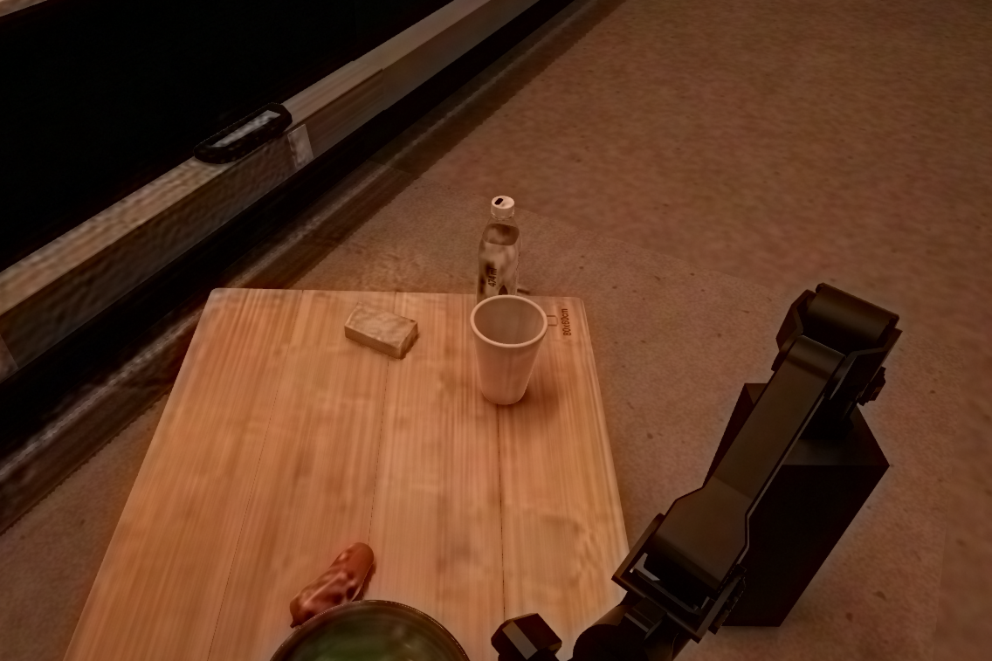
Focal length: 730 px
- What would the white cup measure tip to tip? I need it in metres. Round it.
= 0.14
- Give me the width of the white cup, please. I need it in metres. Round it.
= 0.09
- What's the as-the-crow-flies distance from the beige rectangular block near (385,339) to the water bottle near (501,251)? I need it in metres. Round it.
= 0.21
